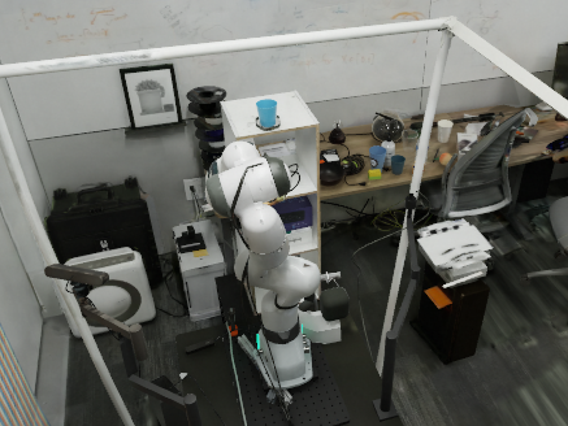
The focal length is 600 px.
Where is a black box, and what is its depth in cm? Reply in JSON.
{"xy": [446, 329], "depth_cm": 297.8}
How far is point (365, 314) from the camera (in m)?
3.300
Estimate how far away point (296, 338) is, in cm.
182.9
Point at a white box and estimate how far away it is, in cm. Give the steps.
Location: (198, 287)
Edges: (180, 274), (225, 265)
Apparent span = sqrt((225 - 180)^2 + (274 - 265)^2) = 46 px
Actual span: about 23.1 cm
Distance from the camera = focal length * actual span / apparent span = 600 * 23.1 / 46 = 301.3 cm
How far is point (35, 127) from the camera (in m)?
2.995
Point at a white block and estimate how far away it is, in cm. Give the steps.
Location: (463, 259)
Edges: (439, 223), (477, 280)
Apparent span = sqrt((477 - 439)^2 + (280 - 223)^2) = 69 px
Actual span: about 33.3 cm
Distance from the camera = focal length * actual span / apparent span = 600 * 33.3 / 69 = 289.6 cm
